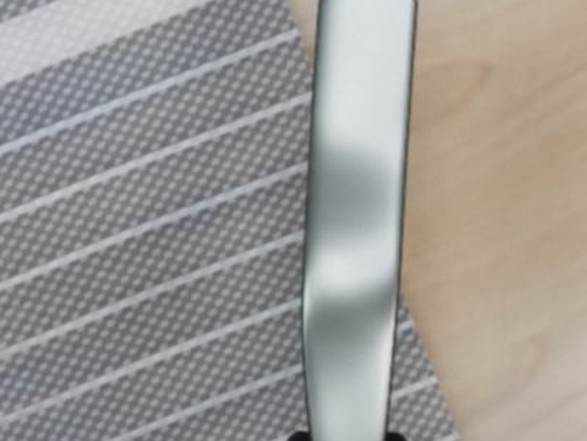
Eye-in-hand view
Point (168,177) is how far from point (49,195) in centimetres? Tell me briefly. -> Roughly 2.4cm.
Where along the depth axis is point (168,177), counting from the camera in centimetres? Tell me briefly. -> Looks like 15.2cm.
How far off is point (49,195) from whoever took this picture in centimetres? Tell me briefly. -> It's 15.4cm away.
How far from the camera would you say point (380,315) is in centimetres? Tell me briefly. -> Its depth is about 9.6cm.
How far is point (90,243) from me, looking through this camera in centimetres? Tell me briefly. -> Around 15.4cm.
